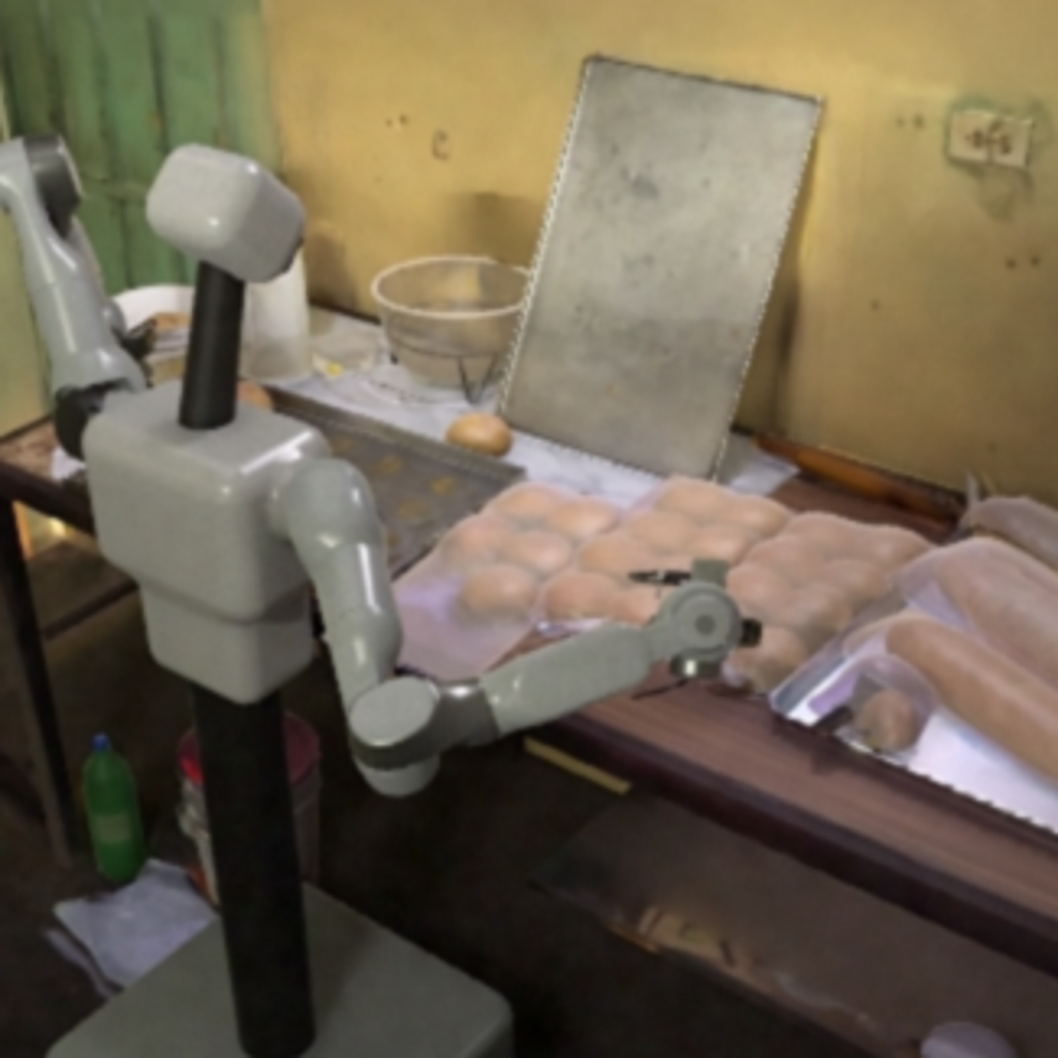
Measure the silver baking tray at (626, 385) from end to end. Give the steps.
Physical size ≈ 64.8 cm
Edge pixels: (605, 461), (704, 75)
Size in the image = √((704 - 605)² + (461 - 75)²) = 398 px
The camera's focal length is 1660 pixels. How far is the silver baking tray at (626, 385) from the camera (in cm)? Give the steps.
Depth = focal length × physical size / size in the image = 1660 × 64.8 / 398 = 270.3 cm
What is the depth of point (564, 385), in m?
2.877
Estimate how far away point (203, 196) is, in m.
1.894
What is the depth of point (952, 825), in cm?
201.8
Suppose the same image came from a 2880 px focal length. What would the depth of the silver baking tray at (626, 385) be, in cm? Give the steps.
Depth = focal length × physical size / size in the image = 2880 × 64.8 / 398 = 468.9 cm
